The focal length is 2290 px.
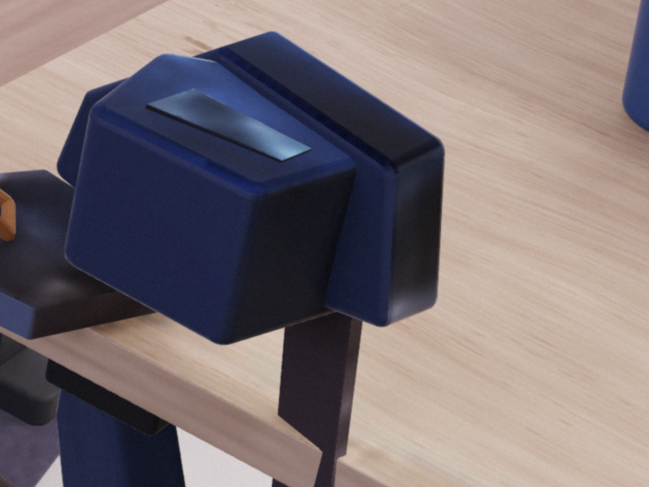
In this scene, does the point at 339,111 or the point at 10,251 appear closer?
the point at 339,111

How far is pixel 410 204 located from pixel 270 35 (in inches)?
2.04

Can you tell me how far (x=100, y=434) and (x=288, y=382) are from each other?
0.060 m

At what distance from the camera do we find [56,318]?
0.480m

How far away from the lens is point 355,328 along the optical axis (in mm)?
455

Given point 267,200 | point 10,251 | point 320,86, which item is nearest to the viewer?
point 267,200

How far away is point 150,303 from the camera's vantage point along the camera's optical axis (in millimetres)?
438

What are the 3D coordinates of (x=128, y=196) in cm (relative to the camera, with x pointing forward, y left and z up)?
(43.1, 3.7, 0.9)

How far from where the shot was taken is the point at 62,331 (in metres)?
0.483

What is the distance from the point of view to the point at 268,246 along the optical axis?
42.4 cm

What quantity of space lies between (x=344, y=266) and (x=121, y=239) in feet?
0.141

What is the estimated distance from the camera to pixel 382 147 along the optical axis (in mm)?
429

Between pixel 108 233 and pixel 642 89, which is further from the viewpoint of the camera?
pixel 642 89

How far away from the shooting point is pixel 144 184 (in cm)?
42.7

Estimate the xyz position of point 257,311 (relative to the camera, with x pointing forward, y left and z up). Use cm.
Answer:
(43.3, 1.3, -1.3)

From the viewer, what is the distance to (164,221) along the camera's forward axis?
1.405ft

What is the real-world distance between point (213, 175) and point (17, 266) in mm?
83

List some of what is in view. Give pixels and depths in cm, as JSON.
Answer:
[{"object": "blue clamp", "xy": [260, 213], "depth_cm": 41.8}]
